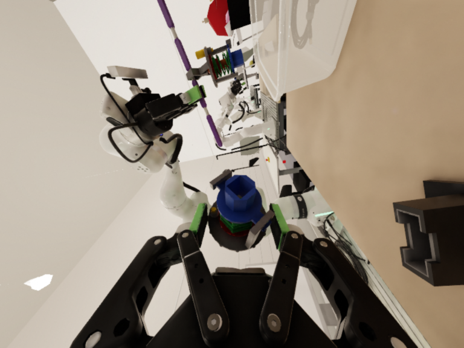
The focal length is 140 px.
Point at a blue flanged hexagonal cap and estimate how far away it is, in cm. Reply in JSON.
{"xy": [238, 209], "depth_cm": 11.0}
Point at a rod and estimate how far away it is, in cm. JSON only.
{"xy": [183, 56], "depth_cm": 26.2}
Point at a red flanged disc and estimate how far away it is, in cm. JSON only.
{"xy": [235, 234], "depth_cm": 13.6}
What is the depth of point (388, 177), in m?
0.209
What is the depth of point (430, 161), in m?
0.157
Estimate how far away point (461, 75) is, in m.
0.125
